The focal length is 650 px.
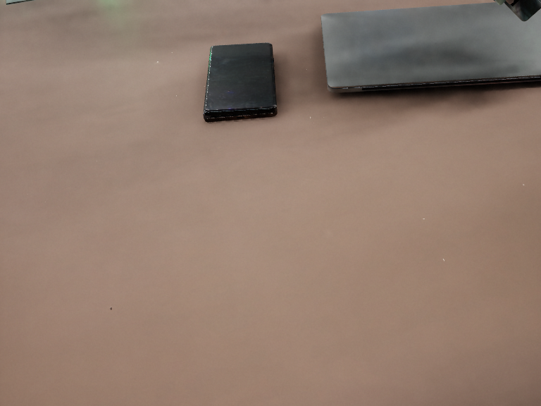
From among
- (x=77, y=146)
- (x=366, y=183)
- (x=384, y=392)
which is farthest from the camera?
(x=77, y=146)

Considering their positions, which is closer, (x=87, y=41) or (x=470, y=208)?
(x=470, y=208)

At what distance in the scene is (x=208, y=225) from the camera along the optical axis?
19.27 inches

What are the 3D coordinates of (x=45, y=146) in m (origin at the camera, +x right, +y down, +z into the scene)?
(-0.213, -0.054, 0.611)

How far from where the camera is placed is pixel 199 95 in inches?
26.58

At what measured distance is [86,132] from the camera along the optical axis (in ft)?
2.06

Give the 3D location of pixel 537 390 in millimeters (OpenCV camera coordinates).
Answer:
(143, 100, 346)

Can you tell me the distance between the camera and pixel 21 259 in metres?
0.47

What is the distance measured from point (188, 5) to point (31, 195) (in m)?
0.47

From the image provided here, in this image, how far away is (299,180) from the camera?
53.0 cm

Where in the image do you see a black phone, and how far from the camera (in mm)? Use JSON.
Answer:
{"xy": [229, 91], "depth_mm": 645}

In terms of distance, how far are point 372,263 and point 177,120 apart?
11.00 inches

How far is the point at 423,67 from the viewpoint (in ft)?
2.14

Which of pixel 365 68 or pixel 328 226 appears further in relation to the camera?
pixel 365 68

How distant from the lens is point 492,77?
24.65 inches

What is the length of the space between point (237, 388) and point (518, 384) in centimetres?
15.4

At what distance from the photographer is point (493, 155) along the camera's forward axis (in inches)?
21.16

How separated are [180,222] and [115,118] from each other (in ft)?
0.66
